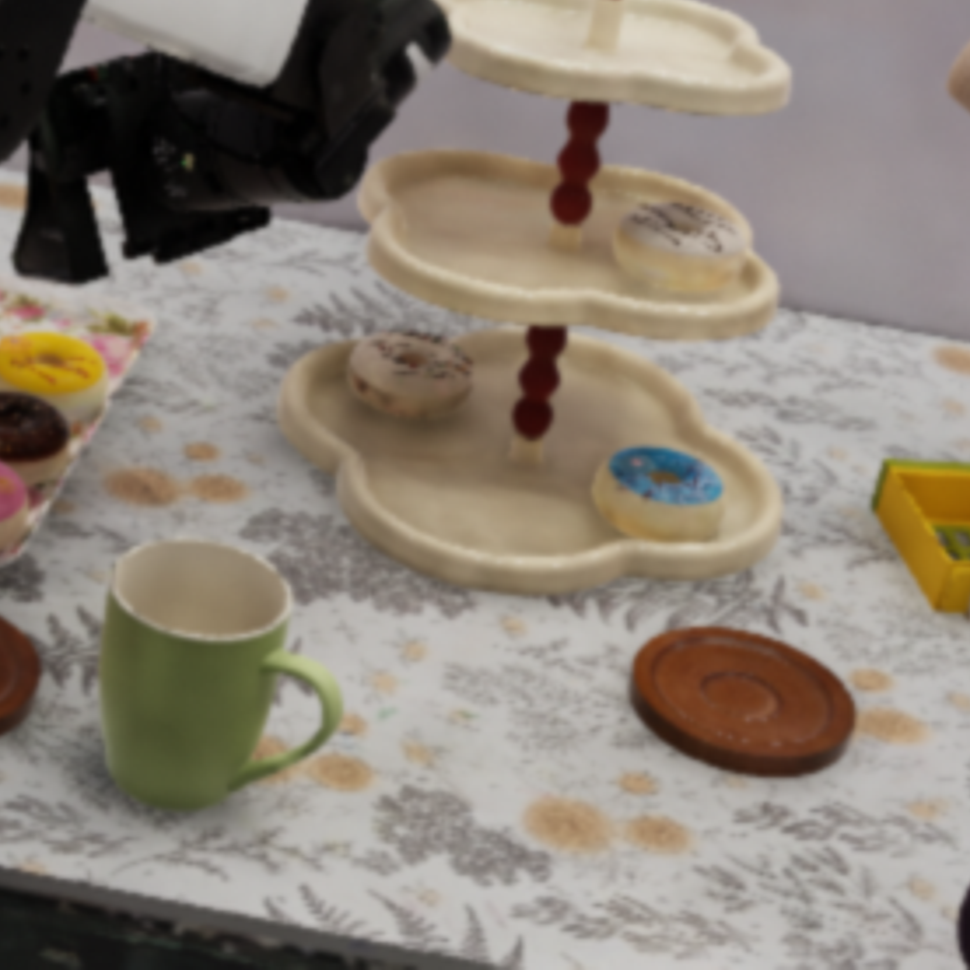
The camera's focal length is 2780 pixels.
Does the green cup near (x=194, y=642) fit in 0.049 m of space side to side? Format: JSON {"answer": false}
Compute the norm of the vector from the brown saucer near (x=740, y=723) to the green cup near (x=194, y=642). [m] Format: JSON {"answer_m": 0.31}
